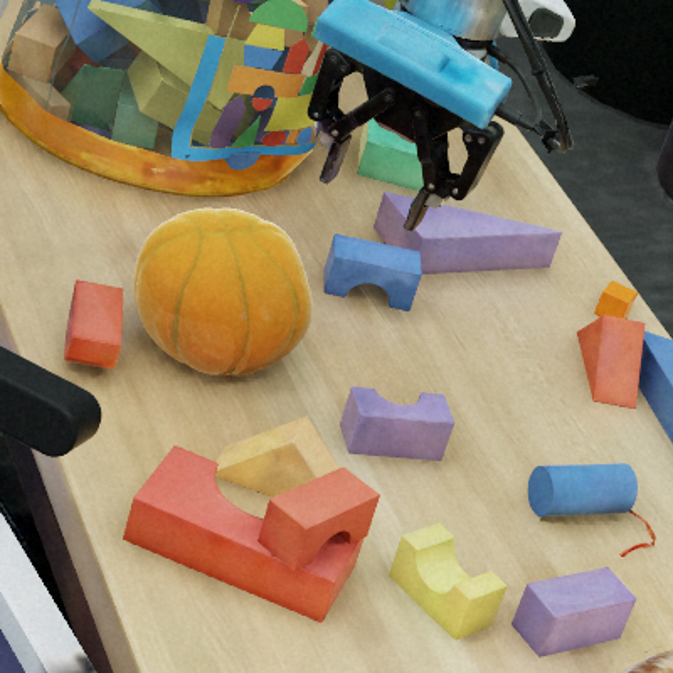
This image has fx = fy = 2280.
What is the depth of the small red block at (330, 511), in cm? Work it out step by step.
Real size ≈ 8.6 cm
Endpoints: (262, 545), (374, 490)
Apparent size = √((374 − 262)² + (545 − 490)²) = 125 px
Depth = focal length × real size / apparent size = 2280 × 8.6 / 125 = 156.9 cm
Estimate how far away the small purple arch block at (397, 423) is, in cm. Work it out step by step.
Real size ≈ 8.5 cm
Endpoints: (341, 419), (452, 428)
Apparent size = √((452 − 341)² + (428 − 419)²) = 111 px
Depth = focal length × real size / apparent size = 2280 × 8.5 / 111 = 174.6 cm
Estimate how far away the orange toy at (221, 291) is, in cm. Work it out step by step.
Real size ≈ 13.5 cm
Endpoints: (133, 291), (311, 291)
Apparent size = 311 − 133 = 178 px
Depth = focal length × real size / apparent size = 2280 × 13.5 / 178 = 172.9 cm
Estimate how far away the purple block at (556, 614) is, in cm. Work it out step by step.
Real size ≈ 9.1 cm
Endpoints: (511, 625), (635, 597)
Apparent size = √((635 − 511)² + (625 − 597)²) = 127 px
Depth = focal length × real size / apparent size = 2280 × 9.1 / 127 = 163.4 cm
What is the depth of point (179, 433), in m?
1.689
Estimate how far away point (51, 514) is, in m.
1.692
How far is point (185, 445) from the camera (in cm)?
167.9
